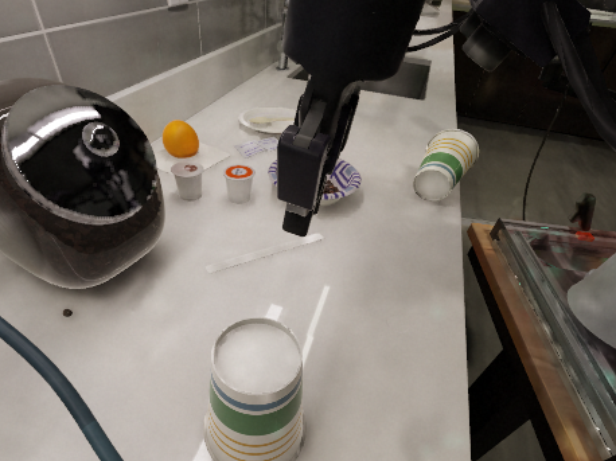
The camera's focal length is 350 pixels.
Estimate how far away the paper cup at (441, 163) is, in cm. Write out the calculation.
Physical size ≈ 13.4 cm
Edges: (416, 193), (468, 133)
Size in the image = √((468 − 416)² + (193 − 133)²) = 79 px
Distance = focal length × physical size ÷ size in the image = 350 × 13.4 ÷ 79 = 59.4 cm
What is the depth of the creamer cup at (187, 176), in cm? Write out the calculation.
Physical size ≈ 6.2 cm
Edges: (187, 161), (187, 201)
Size in the image = 201 − 161 = 40 px
Distance = focal length × physical size ÷ size in the image = 350 × 6.2 ÷ 40 = 54.2 cm
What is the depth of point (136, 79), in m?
0.630
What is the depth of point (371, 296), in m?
0.426
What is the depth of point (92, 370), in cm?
33.6
